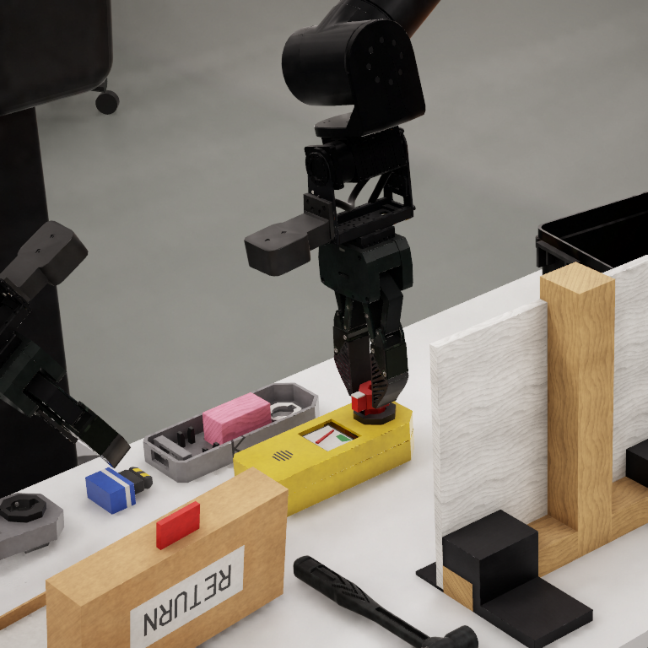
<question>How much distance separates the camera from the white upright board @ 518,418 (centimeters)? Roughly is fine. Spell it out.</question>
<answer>one hundred eighty-two centimetres</answer>
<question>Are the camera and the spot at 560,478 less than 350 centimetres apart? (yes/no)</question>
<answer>yes</answer>
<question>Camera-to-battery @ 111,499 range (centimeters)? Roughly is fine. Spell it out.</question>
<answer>one hundred ninety-eight centimetres</answer>
